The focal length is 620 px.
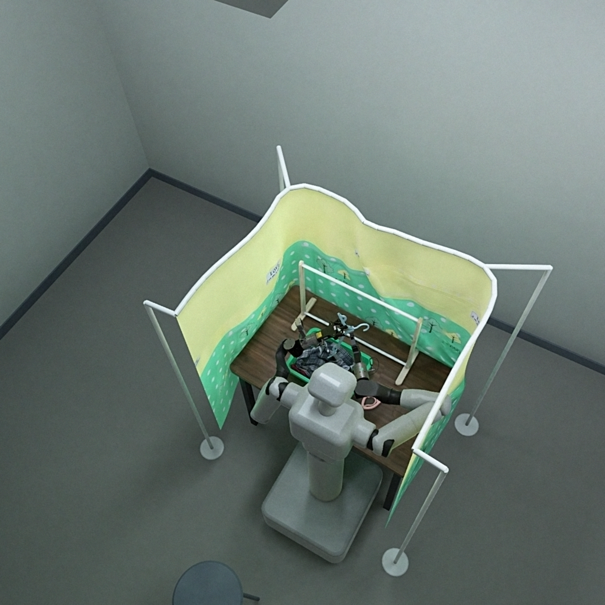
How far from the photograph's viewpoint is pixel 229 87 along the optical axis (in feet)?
11.731

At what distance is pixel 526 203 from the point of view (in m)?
3.100

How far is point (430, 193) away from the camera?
133.51 inches

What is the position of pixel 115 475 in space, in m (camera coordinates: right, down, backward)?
(-1.068, 0.990, -3.568)

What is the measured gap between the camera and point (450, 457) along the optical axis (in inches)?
140.51

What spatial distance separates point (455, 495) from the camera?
3455 mm

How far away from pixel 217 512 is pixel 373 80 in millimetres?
2409

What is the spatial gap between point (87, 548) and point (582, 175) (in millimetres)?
3122

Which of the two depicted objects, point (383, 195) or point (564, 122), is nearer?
point (564, 122)

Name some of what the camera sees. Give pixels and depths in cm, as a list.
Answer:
- clothing rack (302, 295): 306.0 cm

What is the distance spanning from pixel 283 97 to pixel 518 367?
2.139 meters

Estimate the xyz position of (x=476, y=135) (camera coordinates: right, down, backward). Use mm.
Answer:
(820, -786, -2938)

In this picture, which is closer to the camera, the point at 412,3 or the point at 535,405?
the point at 412,3

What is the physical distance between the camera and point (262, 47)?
3.203 m

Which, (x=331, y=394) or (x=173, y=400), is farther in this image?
(x=173, y=400)

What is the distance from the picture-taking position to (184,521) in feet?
11.226

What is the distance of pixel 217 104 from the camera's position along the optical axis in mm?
3748

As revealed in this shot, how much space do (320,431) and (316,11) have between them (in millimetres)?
1891
